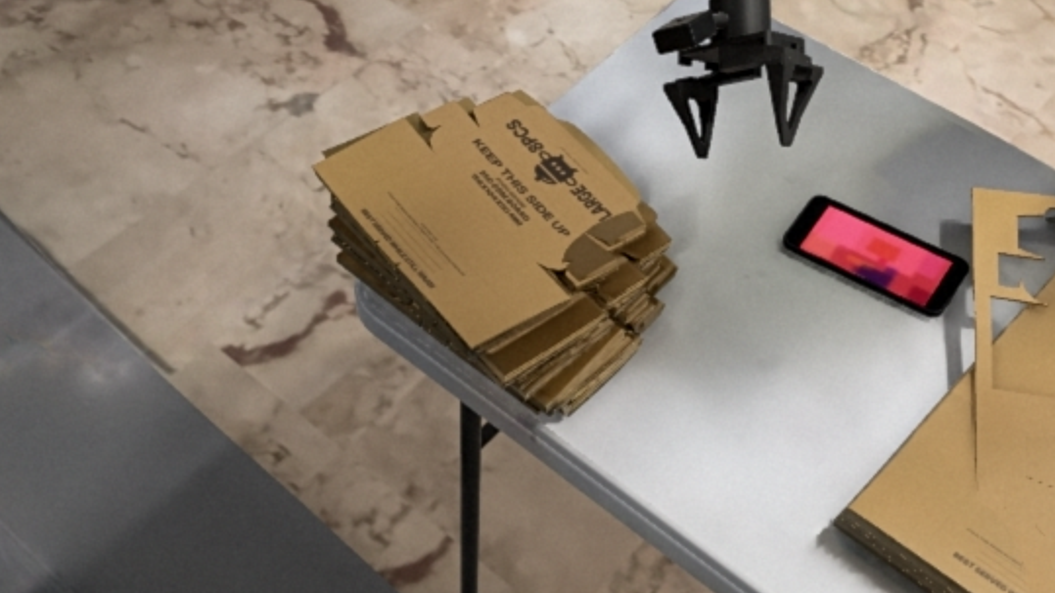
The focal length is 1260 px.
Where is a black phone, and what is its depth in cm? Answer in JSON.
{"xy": [934, 284], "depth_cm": 122.1}
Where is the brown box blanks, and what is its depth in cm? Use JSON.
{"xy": [462, 198], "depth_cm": 115.4}
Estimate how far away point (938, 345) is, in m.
1.192
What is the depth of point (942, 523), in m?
1.043
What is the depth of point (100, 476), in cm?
200.9
